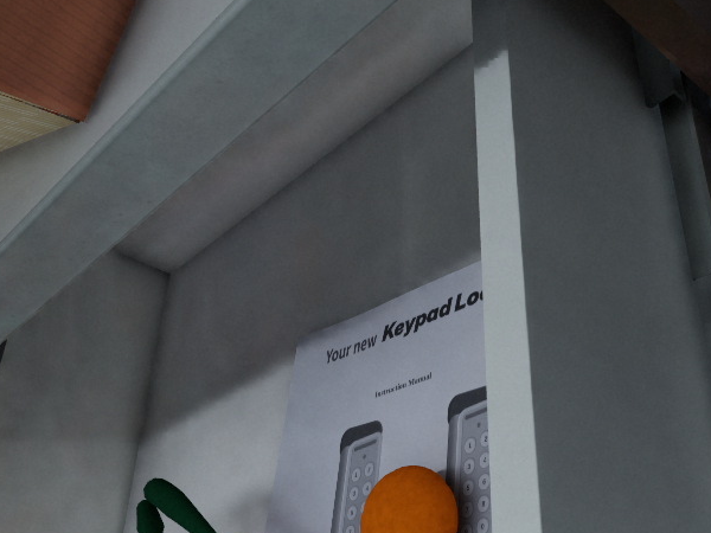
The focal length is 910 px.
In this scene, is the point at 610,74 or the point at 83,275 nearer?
the point at 610,74

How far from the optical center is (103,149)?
0.282m

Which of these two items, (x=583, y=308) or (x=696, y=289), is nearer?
(x=583, y=308)

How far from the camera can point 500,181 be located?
23.1 cm

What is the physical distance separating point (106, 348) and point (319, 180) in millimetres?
178

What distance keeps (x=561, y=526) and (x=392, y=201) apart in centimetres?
27.7

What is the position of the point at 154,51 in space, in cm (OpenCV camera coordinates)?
(-5.9, -6.4, 27.3)

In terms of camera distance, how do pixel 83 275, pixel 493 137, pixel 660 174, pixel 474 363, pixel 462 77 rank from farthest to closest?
pixel 83 275 > pixel 462 77 > pixel 474 363 > pixel 660 174 > pixel 493 137

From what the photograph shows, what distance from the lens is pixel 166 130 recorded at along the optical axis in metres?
0.274

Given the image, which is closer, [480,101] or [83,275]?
[480,101]

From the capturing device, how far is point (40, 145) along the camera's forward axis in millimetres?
341

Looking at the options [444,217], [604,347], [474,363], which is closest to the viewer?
[604,347]

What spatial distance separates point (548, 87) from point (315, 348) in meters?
0.213

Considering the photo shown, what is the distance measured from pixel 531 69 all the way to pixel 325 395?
0.676ft

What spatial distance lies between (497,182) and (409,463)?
0.157m

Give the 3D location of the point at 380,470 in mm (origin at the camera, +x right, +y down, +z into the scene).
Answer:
(10, 83, 364)

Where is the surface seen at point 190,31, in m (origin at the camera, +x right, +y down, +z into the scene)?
(-0.045, -0.065, 0.254)

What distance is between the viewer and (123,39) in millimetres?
307

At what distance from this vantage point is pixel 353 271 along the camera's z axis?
44.6cm

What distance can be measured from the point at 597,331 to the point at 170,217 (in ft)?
1.301

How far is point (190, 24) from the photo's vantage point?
25.6cm

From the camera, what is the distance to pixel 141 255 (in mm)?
610

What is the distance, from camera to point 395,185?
0.448 metres
